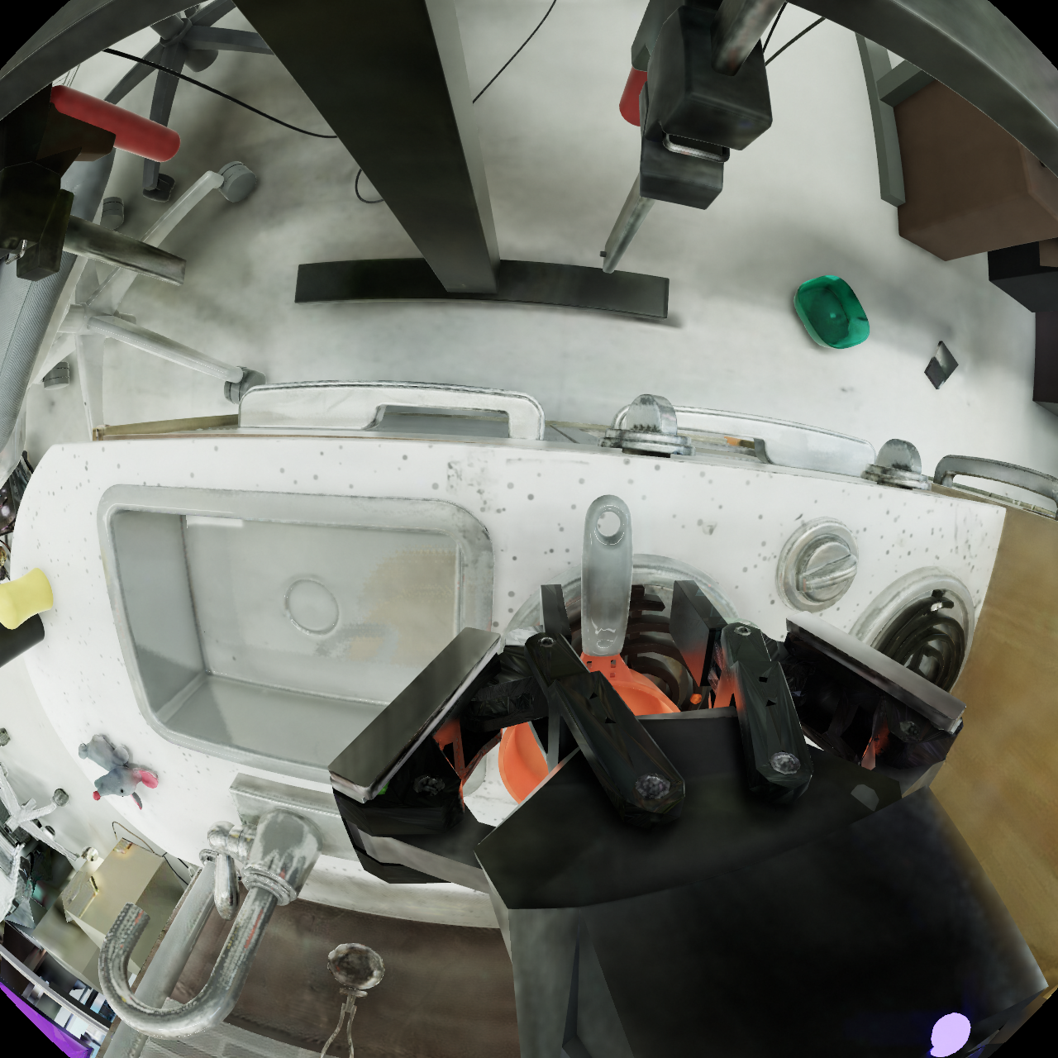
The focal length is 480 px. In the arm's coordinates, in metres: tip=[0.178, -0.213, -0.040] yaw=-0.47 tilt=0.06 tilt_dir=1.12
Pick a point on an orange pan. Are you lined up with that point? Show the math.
Orange pan: pixel (610, 567)
Going straight down, the gripper lands at: (613, 599)
Gap right in the picture ≈ -0.002 m
Gap up in the picture ≈ 0.013 m
Picture right, in the arm's axes = (cos(yaw), sin(yaw)) = (cos(-0.47), sin(-0.47)) = (0.892, -0.453)
Picture up, in the arm's axes = (-sin(yaw), cos(yaw)) = (0.453, 0.892)
Move = gap right · picture right + gap up · picture up = -0.002 · (0.892, -0.453) + 0.013 · (0.453, 0.892) = (0.004, 0.013) m
Goal = tip + move = (0.178, -0.213) + (0.004, 0.013) = (0.182, -0.200) m
Length of the move = √(0.004² + 0.013²) = 0.014 m
Lined up (within 0.02 m)? 0.014 < 0.02, so yes
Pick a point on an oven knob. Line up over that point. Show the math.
Oven knob: pixel (660, 426)
Going straight down, the gripper lands at: (613, 599)
Gap right in the picture ≈ 0.039 m
Gap up in the picture ≈ 0.061 m
Picture right, in the arm's axes = (cos(yaw), sin(yaw)) = (cos(-0.47), sin(-0.47)) = (0.892, -0.453)
Picture up, in the arm's axes = (-sin(yaw), cos(yaw)) = (0.453, 0.892)
Move = gap right · picture right + gap up · picture up = 0.039 · (0.892, -0.453) + 0.061 · (0.453, 0.892) = (0.062, 0.037) m
Goal = tip + move = (0.178, -0.213) + (0.062, 0.037) = (0.240, -0.176) m
Length of the move = √(0.062² + 0.037²) = 0.072 m
Lined up to begin with (within 0.02 m)? 0.072 ≥ 0.02, so no
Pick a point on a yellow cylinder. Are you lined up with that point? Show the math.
Yellow cylinder: pixel (23, 592)
Going straight down, the gripper lands at: (613, 599)
Gap right in the picture ≈ -0.383 m
Gap up in the picture ≈ -0.021 m
Picture right, in the arm's axes = (cos(yaw), sin(yaw)) = (cos(-0.47), sin(-0.47)) = (0.892, -0.453)
Picture up, in the arm's axes = (-sin(yaw), cos(yaw)) = (0.453, 0.892)
Move = gap right · picture right + gap up · picture up = -0.383 · (0.892, -0.453) + (-0.021) · (0.453, 0.892) = (-0.351, 0.155) m
Goal = tip + move = (0.178, -0.213) + (-0.351, 0.155) = (-0.173, -0.058) m
Length of the move = √((-0.351)² + 0.155²) = 0.384 m
Lined up (within 0.02 m)? 0.384 ≥ 0.02, so no
